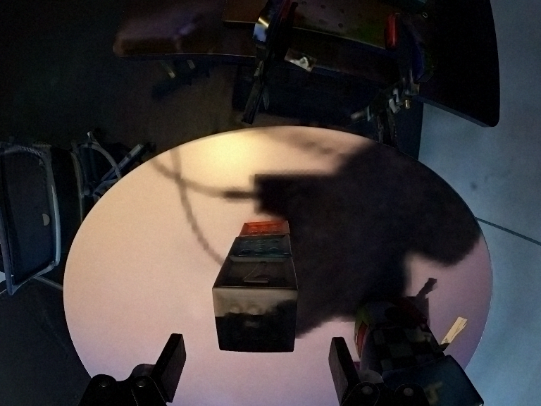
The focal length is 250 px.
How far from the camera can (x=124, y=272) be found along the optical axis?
1.066 feet

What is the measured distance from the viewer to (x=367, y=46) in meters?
0.27

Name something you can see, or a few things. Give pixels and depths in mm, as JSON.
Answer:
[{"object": "seat", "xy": [36, 223], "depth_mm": 548}, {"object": "orange block", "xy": [261, 230], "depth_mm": 277}, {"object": "multicoloured patterned cube", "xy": [398, 305], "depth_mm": 298}, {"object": "grey block", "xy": [252, 288], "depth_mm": 148}]

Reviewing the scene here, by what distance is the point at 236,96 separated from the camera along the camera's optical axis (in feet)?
4.19

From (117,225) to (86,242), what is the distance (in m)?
0.08

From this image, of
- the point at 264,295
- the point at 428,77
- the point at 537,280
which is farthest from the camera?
the point at 537,280

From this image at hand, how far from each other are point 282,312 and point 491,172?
107.4 centimetres

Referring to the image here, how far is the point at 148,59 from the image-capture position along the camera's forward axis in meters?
0.31

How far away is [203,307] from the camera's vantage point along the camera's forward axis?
334mm

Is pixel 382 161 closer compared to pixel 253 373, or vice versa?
pixel 382 161

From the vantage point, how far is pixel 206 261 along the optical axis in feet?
1.04

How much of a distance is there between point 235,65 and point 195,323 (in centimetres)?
130.8

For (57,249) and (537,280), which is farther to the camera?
(57,249)

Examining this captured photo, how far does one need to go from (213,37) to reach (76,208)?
0.88 metres

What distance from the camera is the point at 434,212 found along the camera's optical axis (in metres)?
0.30

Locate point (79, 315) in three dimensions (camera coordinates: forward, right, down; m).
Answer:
(0.348, -0.363, 0.214)

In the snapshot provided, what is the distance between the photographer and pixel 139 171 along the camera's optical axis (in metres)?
0.29

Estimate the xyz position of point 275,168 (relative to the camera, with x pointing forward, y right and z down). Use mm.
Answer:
(294, 5, -40)
